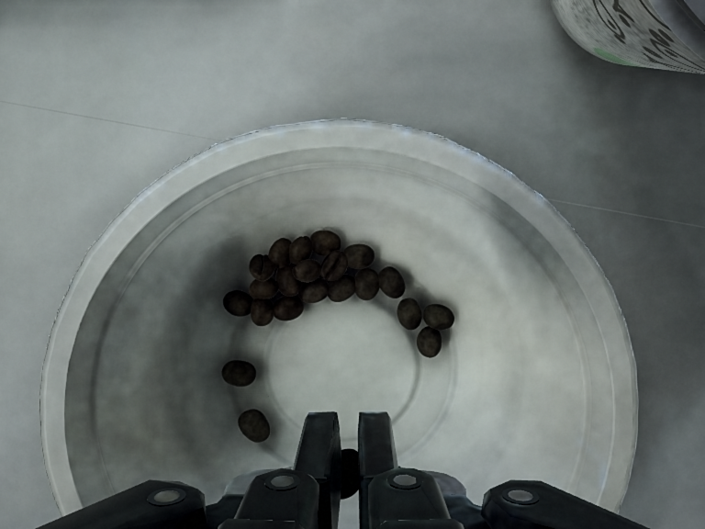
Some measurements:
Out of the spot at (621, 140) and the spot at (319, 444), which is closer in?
spot at (319, 444)
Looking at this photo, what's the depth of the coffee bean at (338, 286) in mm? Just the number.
254
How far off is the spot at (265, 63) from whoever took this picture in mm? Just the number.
251
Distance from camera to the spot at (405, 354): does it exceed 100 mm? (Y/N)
Y
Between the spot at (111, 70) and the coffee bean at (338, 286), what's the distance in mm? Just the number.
96
